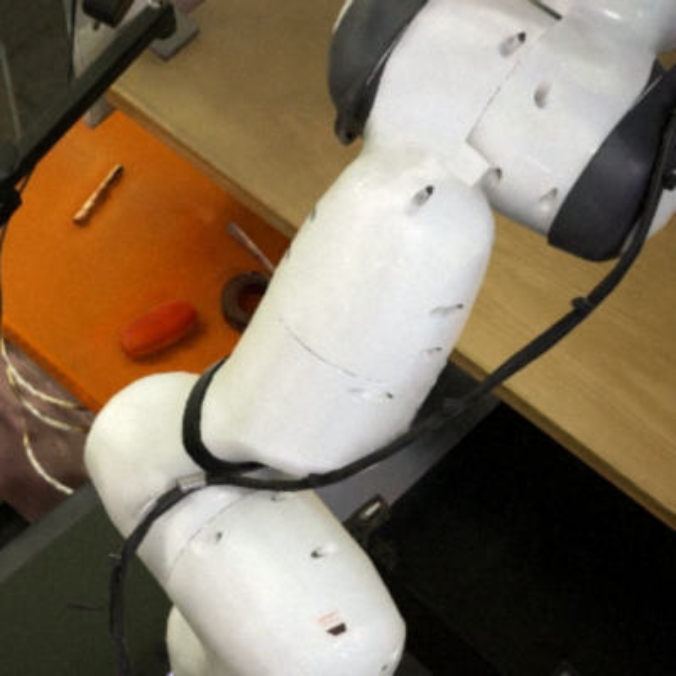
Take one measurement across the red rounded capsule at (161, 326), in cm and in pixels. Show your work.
True size ≈ 8.6 cm
Edge pixels: (120, 347), (195, 309)
Apparent size = √((195 − 120)² + (347 − 309)²) = 84 px
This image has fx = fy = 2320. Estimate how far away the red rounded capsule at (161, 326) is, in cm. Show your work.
Depth = focal length × true size / apparent size = 2320 × 8.6 / 84 = 237.5 cm
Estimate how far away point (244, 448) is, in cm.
134.0
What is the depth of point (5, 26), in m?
3.34
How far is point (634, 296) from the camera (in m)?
2.07
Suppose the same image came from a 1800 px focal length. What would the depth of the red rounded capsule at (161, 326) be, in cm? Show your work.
Depth = focal length × true size / apparent size = 1800 × 8.6 / 84 = 184.3 cm
